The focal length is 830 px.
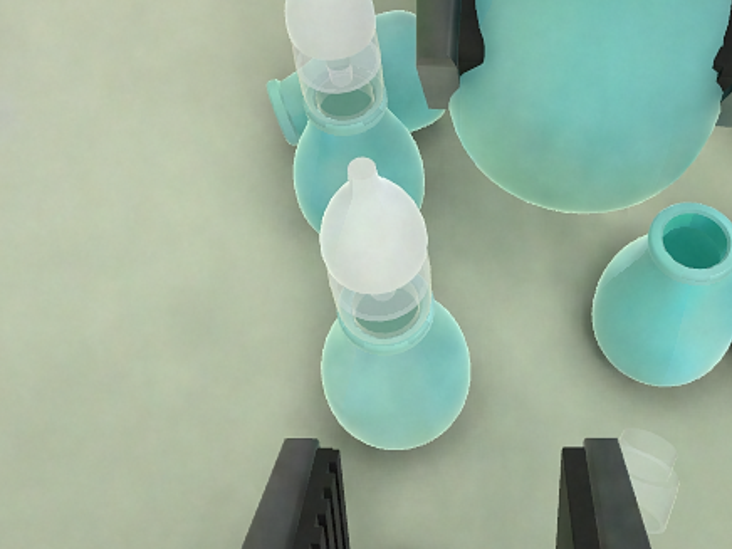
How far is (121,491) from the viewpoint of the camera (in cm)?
22.1

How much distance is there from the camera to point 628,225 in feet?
0.792

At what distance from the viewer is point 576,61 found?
8.5cm

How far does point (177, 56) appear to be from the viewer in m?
0.291

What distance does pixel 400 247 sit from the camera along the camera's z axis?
0.478ft

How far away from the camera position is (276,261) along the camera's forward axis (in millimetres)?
248

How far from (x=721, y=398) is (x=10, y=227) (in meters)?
0.209

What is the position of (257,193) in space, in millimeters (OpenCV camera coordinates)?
(-32, -25, 260)

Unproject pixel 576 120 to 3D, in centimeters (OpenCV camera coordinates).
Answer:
(2.4, -1.7, 8.9)

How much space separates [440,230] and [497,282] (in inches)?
0.95

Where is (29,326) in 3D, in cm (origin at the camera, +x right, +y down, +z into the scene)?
(-9.1, 1.3, 24.6)

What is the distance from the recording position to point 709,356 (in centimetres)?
19.6

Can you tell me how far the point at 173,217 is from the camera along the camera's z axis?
10.20 inches

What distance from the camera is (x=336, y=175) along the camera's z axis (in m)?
0.217

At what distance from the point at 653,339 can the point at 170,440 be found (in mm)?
125
